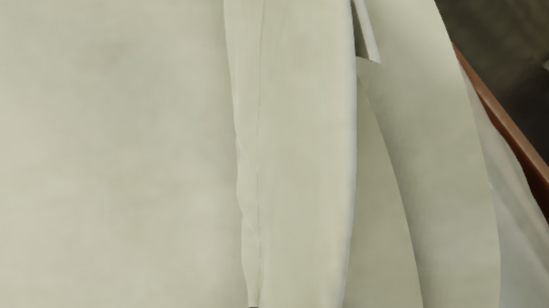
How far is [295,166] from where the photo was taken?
123 millimetres

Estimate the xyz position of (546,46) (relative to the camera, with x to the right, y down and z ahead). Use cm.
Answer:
(32.2, -12.7, 90.4)

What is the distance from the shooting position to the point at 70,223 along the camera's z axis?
0.195 meters

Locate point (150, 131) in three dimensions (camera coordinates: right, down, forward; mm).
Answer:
(-30, -5, 186)

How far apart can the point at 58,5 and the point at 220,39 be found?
41mm

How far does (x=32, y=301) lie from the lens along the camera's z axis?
19.7 centimetres

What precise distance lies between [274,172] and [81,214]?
84 mm

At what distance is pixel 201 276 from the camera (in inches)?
7.13

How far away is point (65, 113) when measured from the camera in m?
0.193

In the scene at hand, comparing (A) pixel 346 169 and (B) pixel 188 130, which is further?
(B) pixel 188 130

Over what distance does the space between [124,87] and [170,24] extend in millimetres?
21

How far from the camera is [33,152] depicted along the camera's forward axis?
7.82 inches

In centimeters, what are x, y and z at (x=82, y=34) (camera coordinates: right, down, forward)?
(-4.5, -2.8, 18.2)

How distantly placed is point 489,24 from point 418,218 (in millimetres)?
764

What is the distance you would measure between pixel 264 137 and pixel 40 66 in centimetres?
8.4

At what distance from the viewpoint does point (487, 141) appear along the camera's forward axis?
40.6cm

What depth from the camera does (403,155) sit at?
0.197m

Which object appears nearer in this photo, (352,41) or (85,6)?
(352,41)

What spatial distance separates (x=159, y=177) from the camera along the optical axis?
0.615ft

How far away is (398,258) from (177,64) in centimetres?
6.7
